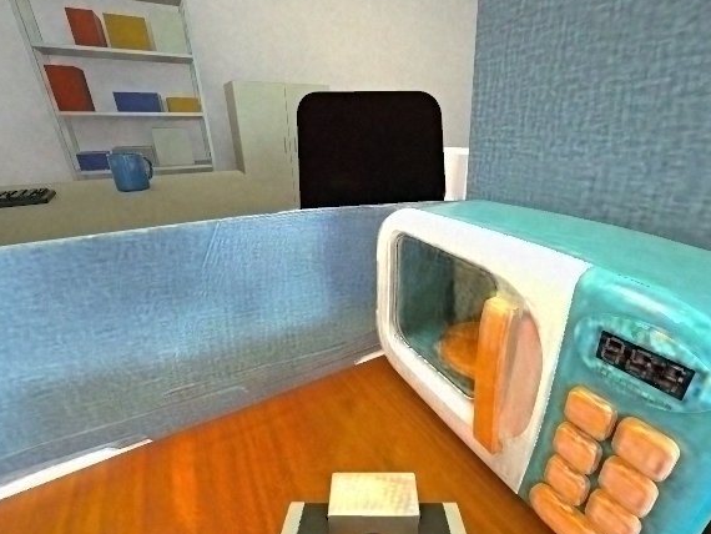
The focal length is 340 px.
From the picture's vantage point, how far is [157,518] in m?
0.200

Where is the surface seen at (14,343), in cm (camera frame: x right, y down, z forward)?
(-31.6, 7.2, 32.9)

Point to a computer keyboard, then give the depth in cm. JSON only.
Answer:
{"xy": [10, 197], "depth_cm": 80.4}

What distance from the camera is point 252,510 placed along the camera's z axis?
201mm

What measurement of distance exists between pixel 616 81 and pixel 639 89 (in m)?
0.014

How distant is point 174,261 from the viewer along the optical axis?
373 mm

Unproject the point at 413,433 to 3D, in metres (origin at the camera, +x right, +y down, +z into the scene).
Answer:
(0.044, 0.123, 0.244)

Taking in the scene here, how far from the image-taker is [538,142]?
25.0cm

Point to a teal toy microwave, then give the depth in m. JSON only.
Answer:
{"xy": [609, 388], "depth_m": 0.133}

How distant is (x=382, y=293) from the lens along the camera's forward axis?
0.287 m

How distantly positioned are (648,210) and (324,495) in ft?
0.868

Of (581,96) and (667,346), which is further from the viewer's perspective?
(581,96)

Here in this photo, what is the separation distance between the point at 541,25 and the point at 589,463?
27.4 centimetres

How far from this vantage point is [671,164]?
18.2 cm

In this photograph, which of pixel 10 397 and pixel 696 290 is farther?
pixel 10 397

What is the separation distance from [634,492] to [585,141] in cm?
20.3

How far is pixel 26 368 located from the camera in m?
0.337

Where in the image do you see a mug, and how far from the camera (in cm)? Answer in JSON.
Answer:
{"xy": [121, 167], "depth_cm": 92.2}

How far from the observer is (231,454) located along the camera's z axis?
9.28 inches

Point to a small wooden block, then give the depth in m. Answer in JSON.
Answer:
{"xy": [362, 502], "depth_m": 0.109}

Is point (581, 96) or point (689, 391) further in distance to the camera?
point (581, 96)
